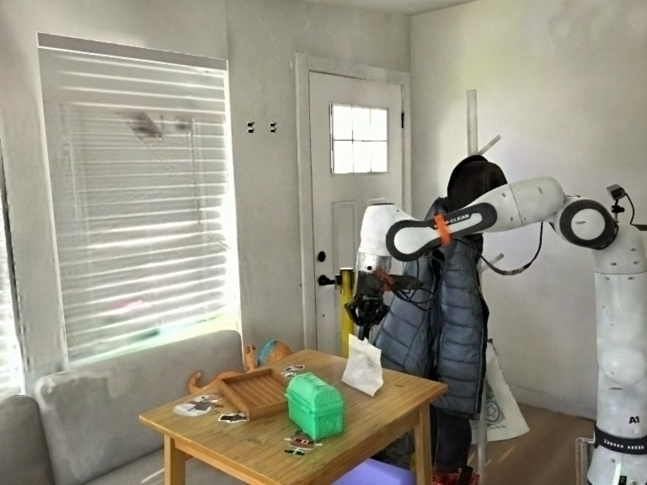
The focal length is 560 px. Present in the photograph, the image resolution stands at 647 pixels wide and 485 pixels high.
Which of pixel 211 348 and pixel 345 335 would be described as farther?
pixel 345 335

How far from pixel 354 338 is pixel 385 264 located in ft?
0.767

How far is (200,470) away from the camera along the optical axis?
213.1 cm

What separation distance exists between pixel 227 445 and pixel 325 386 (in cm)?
24.4

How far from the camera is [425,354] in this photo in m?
1.823

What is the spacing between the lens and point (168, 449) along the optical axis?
4.472 ft

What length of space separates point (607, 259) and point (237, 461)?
0.926m

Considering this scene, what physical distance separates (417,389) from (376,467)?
0.776 m

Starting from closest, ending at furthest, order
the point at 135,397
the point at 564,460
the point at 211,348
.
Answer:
the point at 135,397
the point at 211,348
the point at 564,460

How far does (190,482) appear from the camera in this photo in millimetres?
2059

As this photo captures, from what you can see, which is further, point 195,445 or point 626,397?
point 626,397

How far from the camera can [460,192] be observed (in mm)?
1805

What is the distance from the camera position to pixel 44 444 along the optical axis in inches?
77.69

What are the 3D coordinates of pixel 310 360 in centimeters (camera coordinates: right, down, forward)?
(-3.9, 35.8, 170.2)

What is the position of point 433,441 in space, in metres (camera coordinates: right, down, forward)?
(0.376, 0.682, 1.929)

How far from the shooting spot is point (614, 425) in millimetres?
1321

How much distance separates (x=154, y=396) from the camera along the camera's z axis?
2.245 meters
